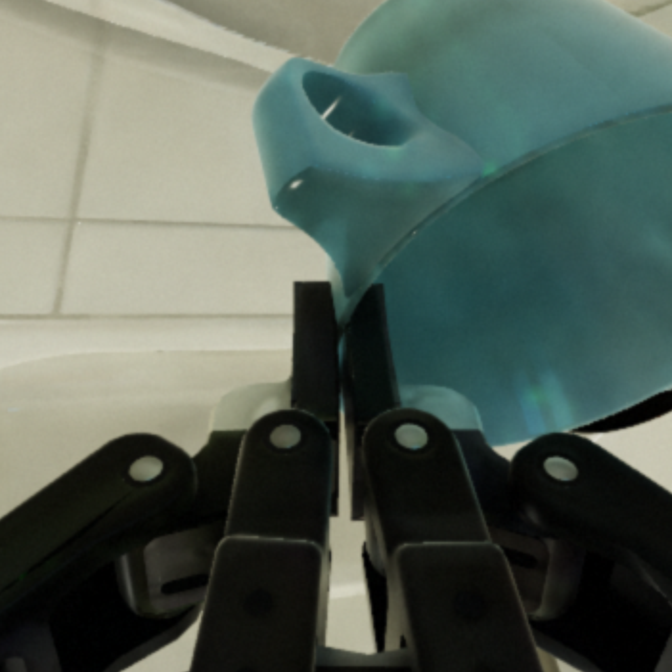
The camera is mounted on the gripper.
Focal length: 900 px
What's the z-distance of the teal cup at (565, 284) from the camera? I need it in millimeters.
215 millimetres
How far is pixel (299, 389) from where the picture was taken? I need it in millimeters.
135 millimetres
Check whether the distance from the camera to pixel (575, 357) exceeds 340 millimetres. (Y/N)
N
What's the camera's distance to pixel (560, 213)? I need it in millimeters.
218 millimetres
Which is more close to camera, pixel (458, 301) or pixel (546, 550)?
pixel (546, 550)
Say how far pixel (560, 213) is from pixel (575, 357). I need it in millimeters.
35 millimetres
